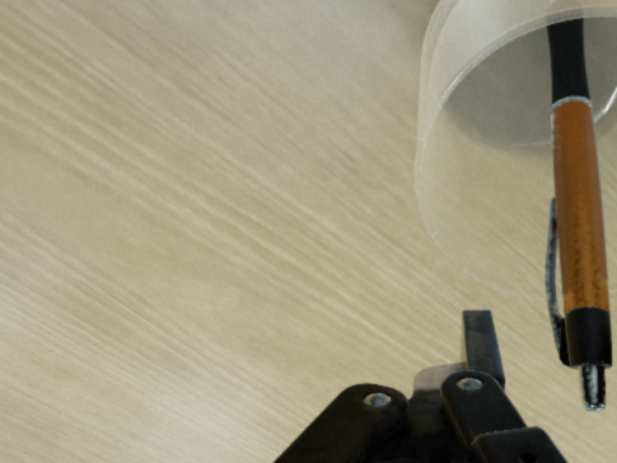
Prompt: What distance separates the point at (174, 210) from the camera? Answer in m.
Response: 0.291

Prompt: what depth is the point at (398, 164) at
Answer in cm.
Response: 25.9

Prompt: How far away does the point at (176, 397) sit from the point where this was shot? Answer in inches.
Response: 14.3

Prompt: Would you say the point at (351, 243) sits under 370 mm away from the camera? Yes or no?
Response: Yes.

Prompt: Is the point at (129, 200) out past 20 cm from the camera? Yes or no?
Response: Yes.

